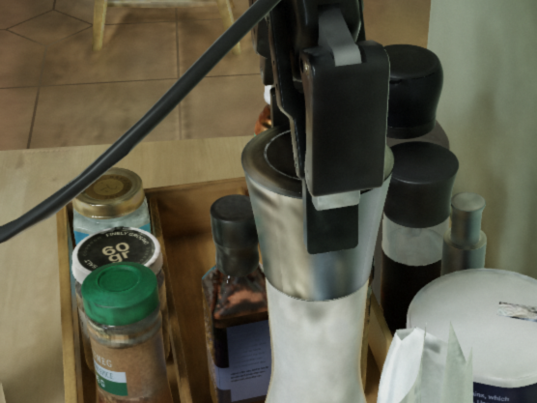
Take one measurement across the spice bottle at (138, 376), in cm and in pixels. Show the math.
True size ≈ 4.0 cm
Opposite edges: (95, 382), (167, 373)
Size in the image = √((167 - 95)² + (382 - 373)²) = 73 px
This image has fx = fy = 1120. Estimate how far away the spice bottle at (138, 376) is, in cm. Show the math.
Distance = focal length × true size / size in the image = 1120 × 4.0 / 73 = 61.4 cm
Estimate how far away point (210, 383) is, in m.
0.69
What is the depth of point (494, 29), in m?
0.76
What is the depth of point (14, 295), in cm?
79.5
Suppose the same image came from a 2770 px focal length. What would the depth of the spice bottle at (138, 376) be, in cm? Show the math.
Distance = focal length × true size / size in the image = 2770 × 4.0 / 73 = 151.8 cm
